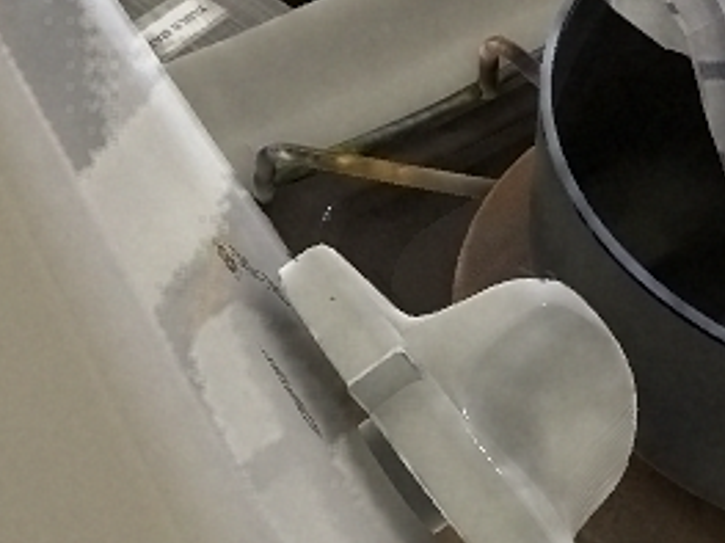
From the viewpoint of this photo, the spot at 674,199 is 34.1 centimetres away.
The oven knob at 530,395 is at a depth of 10.8 centimetres.
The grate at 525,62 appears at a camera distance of 40.2 centimetres.
